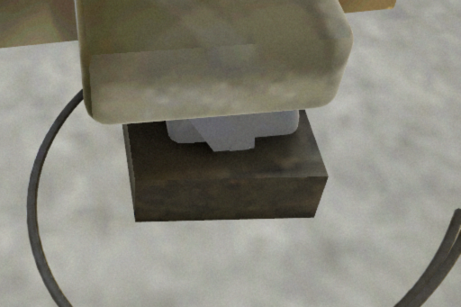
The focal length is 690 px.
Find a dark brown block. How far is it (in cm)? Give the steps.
Pixel: (167, 166)
Endpoints: (129, 177), (323, 162)
Size in the image = sqrt((323 - 129)^2 + (177 - 162)^2) = 195 px
Actual size: about 6.8 cm
Distance from the camera = focal length * actual size / size in the image = 690 * 6.8 / 195 = 24.1 cm
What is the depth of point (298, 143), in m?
0.246
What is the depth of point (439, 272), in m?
0.237
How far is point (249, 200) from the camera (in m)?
0.245
